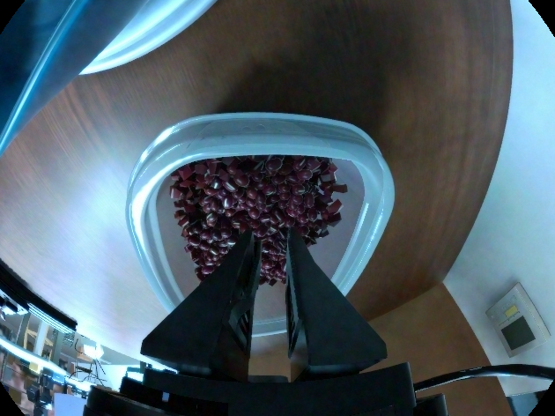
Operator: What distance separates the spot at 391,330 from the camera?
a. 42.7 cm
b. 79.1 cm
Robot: a. 42.7 cm
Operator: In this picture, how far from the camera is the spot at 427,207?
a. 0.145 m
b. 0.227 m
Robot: b. 0.227 m
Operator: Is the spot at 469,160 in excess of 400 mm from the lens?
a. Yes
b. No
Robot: b. No
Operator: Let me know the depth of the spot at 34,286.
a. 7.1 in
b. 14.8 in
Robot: a. 7.1 in
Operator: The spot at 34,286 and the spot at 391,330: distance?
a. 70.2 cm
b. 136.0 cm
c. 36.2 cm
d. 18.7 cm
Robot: a. 70.2 cm
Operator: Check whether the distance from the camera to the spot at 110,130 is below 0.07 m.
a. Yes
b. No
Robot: b. No
